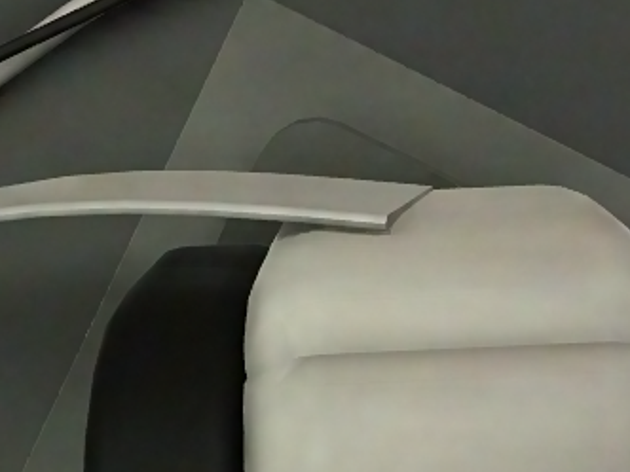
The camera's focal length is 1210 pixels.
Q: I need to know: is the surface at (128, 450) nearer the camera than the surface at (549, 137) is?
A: yes
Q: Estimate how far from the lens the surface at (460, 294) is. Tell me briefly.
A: Roughly 144 millimetres from the viewpoint.
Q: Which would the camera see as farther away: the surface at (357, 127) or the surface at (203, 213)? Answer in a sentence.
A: The farther one is the surface at (357, 127).
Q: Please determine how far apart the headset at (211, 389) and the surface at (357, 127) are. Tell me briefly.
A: Estimated: 95 millimetres.
